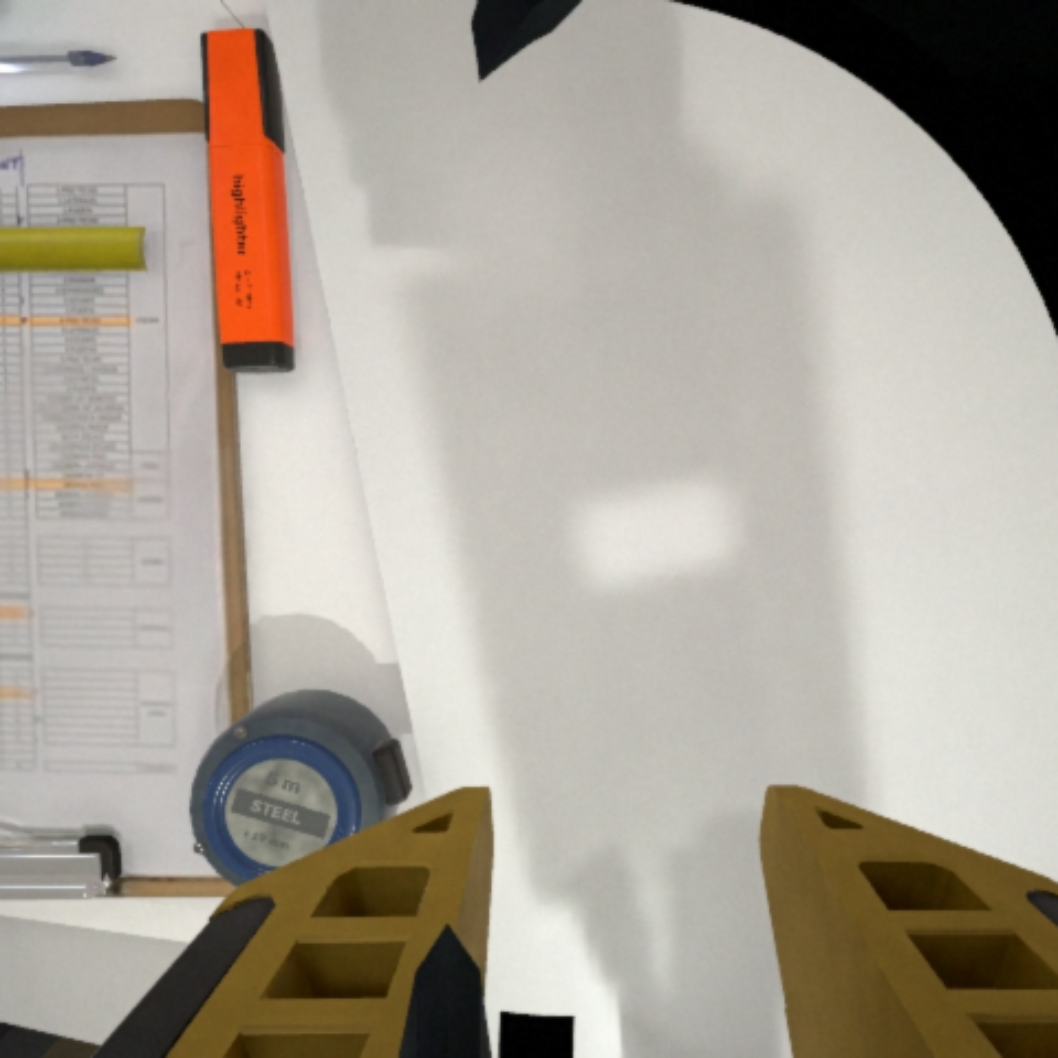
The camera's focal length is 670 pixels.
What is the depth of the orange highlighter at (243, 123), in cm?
24.0
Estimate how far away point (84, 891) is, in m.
0.270
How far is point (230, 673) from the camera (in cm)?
27.3
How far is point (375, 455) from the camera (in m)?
0.252
